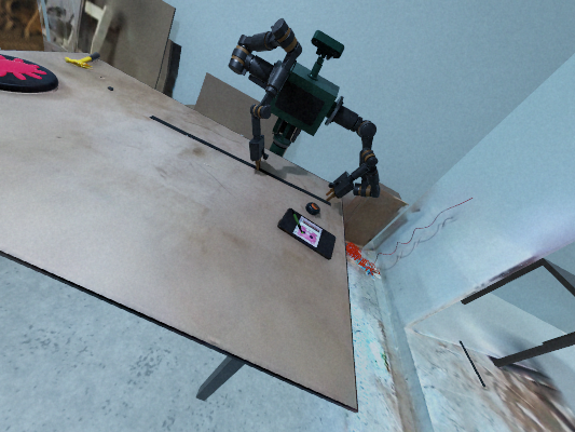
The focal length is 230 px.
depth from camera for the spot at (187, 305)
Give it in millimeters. 559 millimeters
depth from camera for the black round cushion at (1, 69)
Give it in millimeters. 786 millimeters
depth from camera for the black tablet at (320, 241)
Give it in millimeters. 989 millimeters
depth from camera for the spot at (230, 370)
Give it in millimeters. 767 millimeters
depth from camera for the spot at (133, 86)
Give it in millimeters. 1240 millimeters
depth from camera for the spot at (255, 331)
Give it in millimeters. 596 millimeters
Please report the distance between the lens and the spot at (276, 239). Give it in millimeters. 892 millimeters
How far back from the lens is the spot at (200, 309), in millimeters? 567 millimeters
